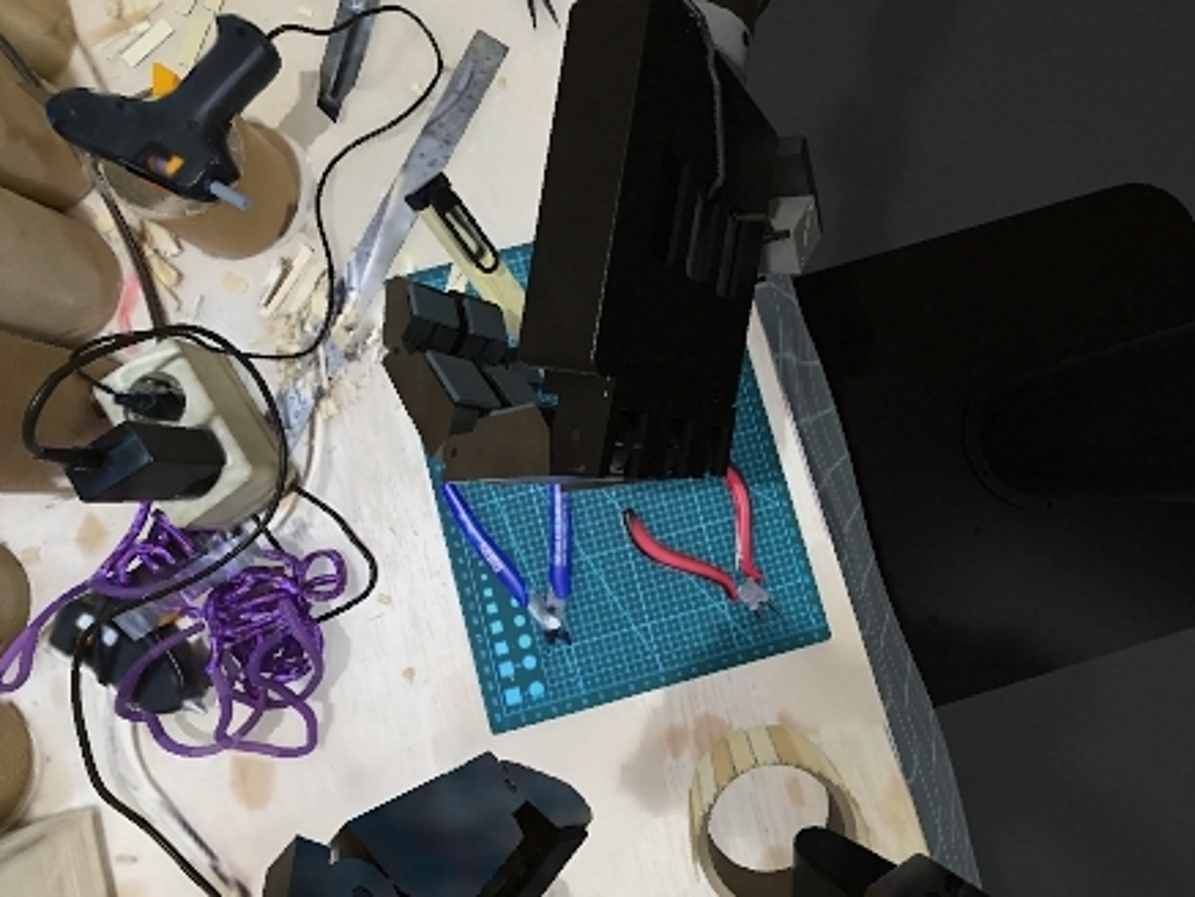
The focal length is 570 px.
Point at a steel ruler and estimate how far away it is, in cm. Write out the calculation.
Location: (400, 214)
Opposite edges: (342, 314), (493, 38)
Size in the image = √((493 - 342)² + (314 - 38)²) = 315 px
True size ≈ 21.8 cm
Depth = focal length · true size / size in the image = 570 · 21.8 / 315 = 39.4 cm
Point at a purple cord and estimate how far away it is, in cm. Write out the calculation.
Location: (233, 630)
Opposite edges: (217, 569), (279, 683)
Size in the image = √((279 - 217)² + (683 - 569)²) = 130 px
True size ≈ 7.6 cm
Depth = focal length · true size / size in the image = 570 · 7.6 / 130 = 33.3 cm
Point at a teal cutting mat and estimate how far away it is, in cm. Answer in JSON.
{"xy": [652, 608], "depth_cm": 36.7}
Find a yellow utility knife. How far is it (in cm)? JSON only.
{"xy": [463, 242], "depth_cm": 27.5}
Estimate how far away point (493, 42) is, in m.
0.400
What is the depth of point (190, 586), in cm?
33.0
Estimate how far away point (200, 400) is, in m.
0.338
